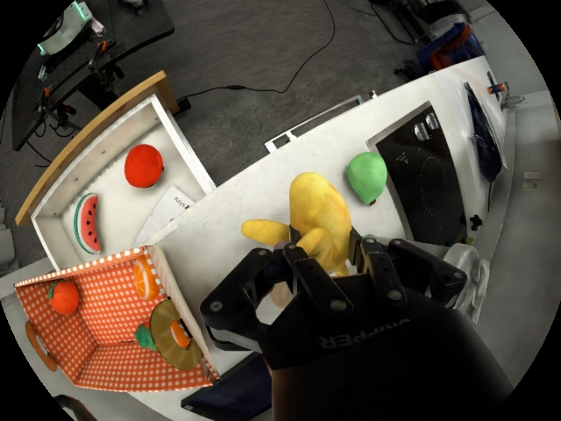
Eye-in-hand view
the oven door at (267, 144) depth from viewpoint (centimeters): 56.4
the checkered basket at (100, 339) depth from viewpoint (centimeters): 19.8
sensor-to-spot at pixel (286, 94) distance (centimeters): 117.7
the red plush toy at (143, 174) depth (from camera) (centimeters): 29.3
line length the fruit plush toy at (70, 303) to the green plush toy at (366, 179) (centimeters): 47.3
camera range to the green plush toy at (366, 179) (centimeters): 26.7
camera depth of the dark blue cloth at (487, 163) (centimeters): 46.4
measured distance the red plush toy at (143, 174) to the dark blue cloth at (487, 163) (centimeters): 104.2
